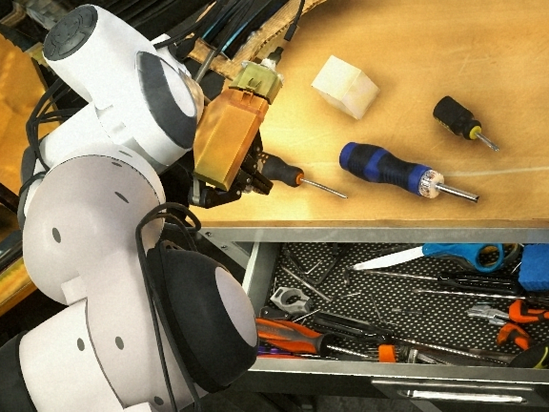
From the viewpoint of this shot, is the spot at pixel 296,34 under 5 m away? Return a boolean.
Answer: True
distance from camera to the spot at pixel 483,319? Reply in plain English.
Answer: 2.03 m.
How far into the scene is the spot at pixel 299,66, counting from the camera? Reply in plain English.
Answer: About 2.18 m.
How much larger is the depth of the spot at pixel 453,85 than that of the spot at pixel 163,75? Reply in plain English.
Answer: The spot at pixel 453,85 is farther by 0.30 m.
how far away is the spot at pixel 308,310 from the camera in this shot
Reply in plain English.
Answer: Depth: 2.15 m.
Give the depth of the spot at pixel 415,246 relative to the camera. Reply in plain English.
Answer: It's about 2.11 m away.
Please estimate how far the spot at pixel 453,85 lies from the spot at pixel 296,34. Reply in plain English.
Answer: The distance is about 0.25 m.
